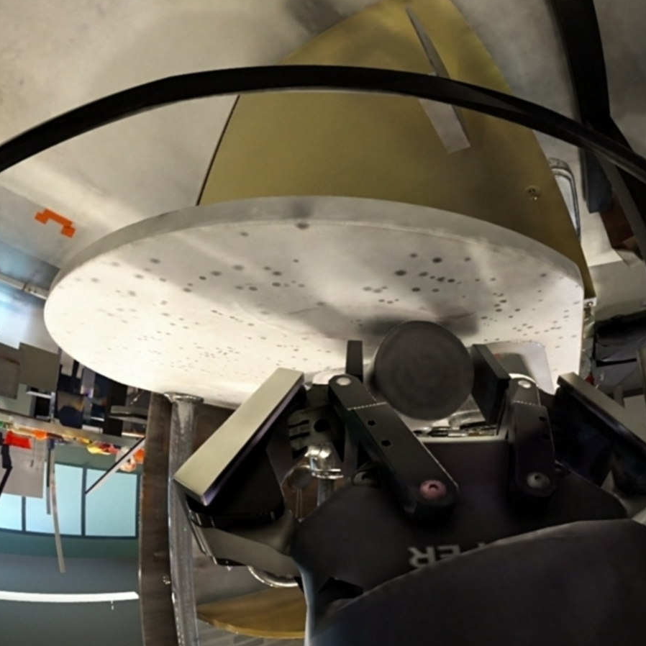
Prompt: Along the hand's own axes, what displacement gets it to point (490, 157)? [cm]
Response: You'd move 5.7 centimeters to the right, 10.1 centimeters up and 7.5 centimeters forward.

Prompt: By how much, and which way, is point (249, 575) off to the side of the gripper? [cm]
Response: About 15.4 centimeters to the left, I think.

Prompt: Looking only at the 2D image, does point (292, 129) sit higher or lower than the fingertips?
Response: Point (292, 129) is higher in the 2D image.

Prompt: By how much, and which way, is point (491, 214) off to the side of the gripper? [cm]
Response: About 4.9 centimeters to the right, I think.

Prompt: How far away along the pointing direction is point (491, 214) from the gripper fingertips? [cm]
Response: About 4.8 centimeters, forward only.

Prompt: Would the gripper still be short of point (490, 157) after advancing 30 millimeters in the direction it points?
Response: Yes

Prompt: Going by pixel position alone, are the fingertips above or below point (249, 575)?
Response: In the picture, the fingertips are above point (249, 575).

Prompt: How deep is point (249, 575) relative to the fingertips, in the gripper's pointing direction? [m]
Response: 0.062 meters forward.

